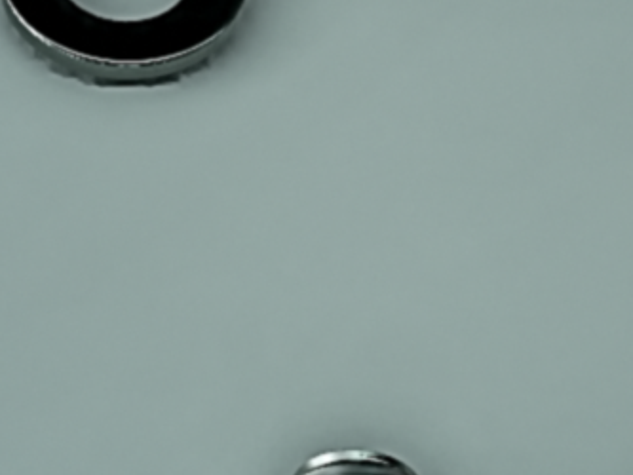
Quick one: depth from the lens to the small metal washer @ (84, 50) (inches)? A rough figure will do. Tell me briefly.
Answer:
6 inches, roughly.
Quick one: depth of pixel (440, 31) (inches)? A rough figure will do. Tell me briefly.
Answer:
7 inches, roughly.
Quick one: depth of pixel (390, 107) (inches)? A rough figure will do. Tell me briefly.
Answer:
6 inches, roughly.
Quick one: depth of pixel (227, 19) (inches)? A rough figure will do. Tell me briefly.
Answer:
6 inches, roughly.
